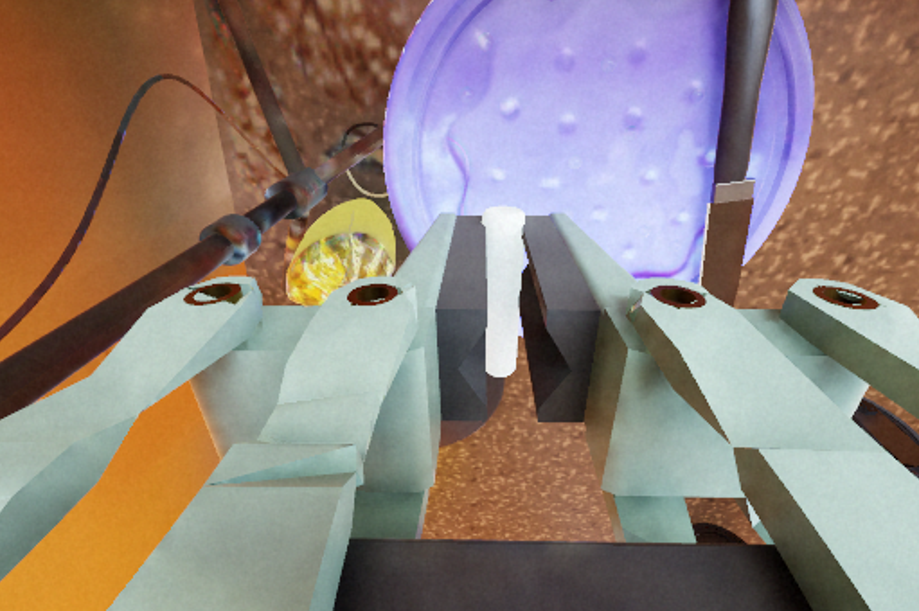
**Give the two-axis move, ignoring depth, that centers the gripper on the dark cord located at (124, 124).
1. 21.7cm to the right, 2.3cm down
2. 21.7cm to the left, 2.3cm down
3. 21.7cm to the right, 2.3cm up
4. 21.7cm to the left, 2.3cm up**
4

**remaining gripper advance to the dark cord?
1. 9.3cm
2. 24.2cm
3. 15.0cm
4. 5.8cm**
3

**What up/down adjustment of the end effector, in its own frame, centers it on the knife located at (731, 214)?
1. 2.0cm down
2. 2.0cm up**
1

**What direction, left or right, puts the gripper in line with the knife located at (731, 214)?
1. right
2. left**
1

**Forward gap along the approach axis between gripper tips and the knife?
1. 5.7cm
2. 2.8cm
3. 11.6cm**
3

